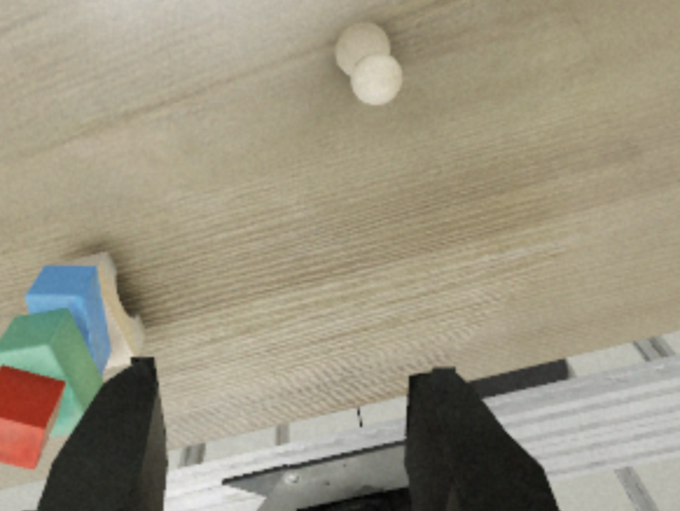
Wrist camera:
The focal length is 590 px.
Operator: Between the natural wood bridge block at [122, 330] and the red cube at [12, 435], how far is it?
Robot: 9.5 centimeters.
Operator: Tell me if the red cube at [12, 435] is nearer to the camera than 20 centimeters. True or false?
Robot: False.
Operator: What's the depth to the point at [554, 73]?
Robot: 29.9 centimeters.
